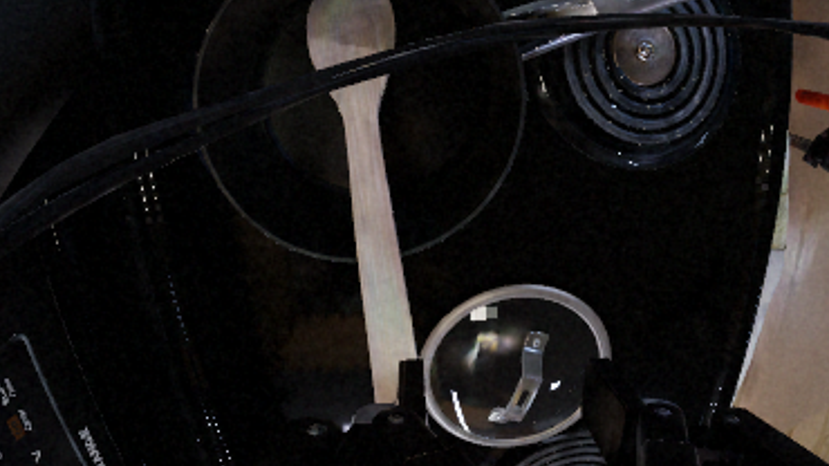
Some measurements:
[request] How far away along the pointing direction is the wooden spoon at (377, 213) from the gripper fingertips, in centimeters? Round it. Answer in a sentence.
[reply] Along the gripper's pointing direction, the wooden spoon at (377, 213) lies ahead of the fingertips by 13 cm.
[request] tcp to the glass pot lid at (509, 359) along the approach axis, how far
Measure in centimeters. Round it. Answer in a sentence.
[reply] The remaining forward travel before the fingers are even with the glass pot lid at (509, 359) is 26 cm.
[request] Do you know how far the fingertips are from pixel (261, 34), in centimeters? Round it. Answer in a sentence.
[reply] Pixel (261, 34) lies roughly 28 cm from the fingertips.
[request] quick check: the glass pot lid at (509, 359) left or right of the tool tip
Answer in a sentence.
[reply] The side of the gripper that the glass pot lid at (509, 359) is on is the right.
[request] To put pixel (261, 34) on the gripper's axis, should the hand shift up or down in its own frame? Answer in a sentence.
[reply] In the gripper's frame, the vertical direction toward pixel (261, 34) is up.
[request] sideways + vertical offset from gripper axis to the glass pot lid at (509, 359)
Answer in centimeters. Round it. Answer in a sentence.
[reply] In gripper coordinates, pointing the fingers straight at the glass pot lid at (509, 359) calls for a shift of 5 cm right and 10 cm down.
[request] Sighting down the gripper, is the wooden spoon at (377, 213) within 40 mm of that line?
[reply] Nope.
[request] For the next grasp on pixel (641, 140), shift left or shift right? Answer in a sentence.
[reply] To grasp pixel (641, 140), the jaws have to slide right.
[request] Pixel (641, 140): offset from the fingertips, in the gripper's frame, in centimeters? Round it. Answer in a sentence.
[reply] The TCP reaches pixel (641, 140) after a tool-frame translation of 14 cm right, 9 cm up and 22 cm forward.
